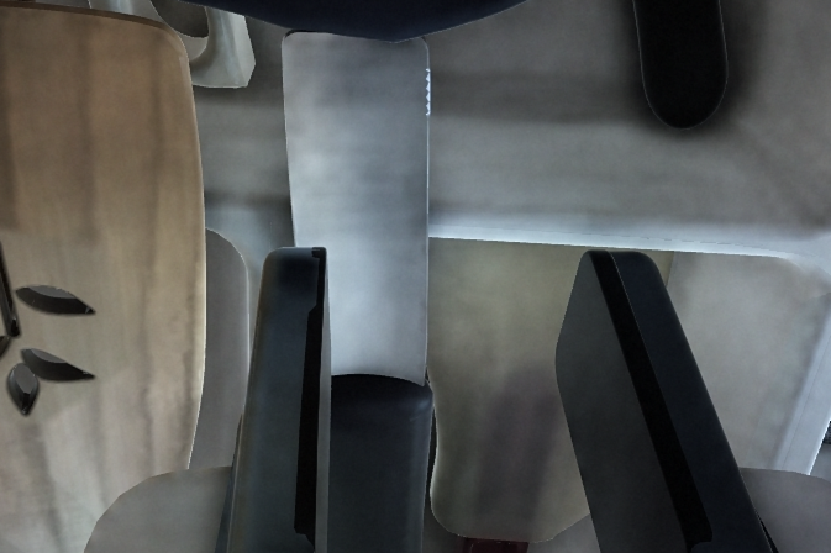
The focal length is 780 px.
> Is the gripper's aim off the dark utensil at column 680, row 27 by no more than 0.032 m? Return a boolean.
False
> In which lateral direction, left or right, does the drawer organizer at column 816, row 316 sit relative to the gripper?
right
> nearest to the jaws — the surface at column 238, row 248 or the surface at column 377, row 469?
surface at column 238, row 248
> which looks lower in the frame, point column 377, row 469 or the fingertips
Point column 377, row 469
